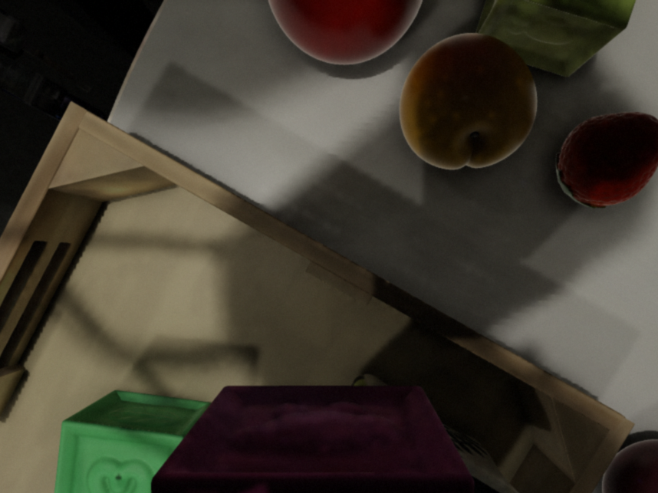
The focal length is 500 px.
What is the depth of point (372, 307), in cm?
26.6
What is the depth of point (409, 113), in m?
0.222
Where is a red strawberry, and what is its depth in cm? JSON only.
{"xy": [629, 159], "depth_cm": 22.1}
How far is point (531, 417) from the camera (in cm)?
25.9
